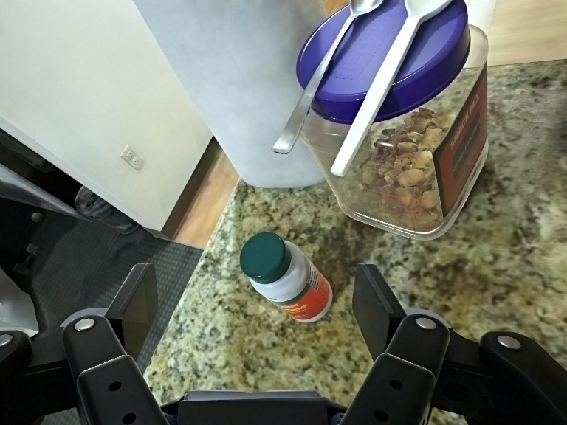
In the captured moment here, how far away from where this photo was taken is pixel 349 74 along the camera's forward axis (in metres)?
0.246

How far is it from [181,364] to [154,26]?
0.333 metres

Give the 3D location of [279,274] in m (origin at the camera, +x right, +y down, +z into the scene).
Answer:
(-0.004, 0.048, 0.281)

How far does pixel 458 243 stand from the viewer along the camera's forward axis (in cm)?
33.8

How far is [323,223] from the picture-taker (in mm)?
405

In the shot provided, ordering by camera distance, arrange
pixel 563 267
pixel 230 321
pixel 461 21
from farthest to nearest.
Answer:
1. pixel 230 321
2. pixel 563 267
3. pixel 461 21

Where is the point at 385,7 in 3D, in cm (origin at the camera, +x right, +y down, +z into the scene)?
(7.1, -14.5, 26.6)

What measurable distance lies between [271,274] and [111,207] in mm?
1890

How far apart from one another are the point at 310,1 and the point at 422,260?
0.242 m

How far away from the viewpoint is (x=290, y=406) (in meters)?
0.077

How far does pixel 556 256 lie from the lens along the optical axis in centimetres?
30.3

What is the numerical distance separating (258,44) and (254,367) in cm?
29.0

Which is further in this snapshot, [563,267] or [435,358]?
[563,267]

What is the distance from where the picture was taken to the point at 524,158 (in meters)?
0.354

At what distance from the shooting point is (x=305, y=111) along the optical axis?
24.7 centimetres

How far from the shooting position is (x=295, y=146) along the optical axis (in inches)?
14.96

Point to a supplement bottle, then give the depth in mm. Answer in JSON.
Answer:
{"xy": [308, 291], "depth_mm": 310}

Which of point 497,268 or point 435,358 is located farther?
point 497,268

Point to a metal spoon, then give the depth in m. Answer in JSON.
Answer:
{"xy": [295, 128], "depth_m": 0.247}
